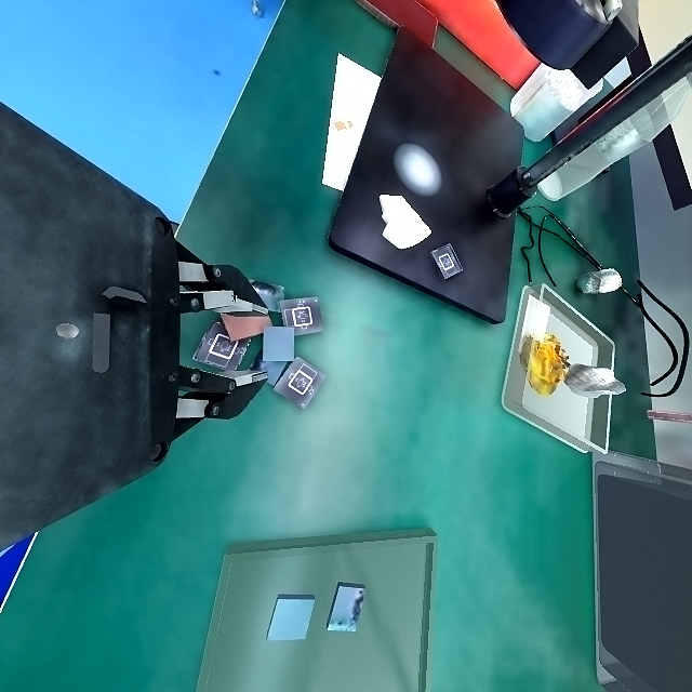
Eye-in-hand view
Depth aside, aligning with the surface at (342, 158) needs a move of 5cm to the right and 23cm up.
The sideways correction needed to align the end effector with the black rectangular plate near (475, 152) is 25cm to the right.
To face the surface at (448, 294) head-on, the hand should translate 19cm to the right and 6cm up.
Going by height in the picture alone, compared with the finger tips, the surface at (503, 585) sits lower.
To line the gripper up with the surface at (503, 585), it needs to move 25cm to the right.
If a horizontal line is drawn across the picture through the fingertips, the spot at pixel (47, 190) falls above it.
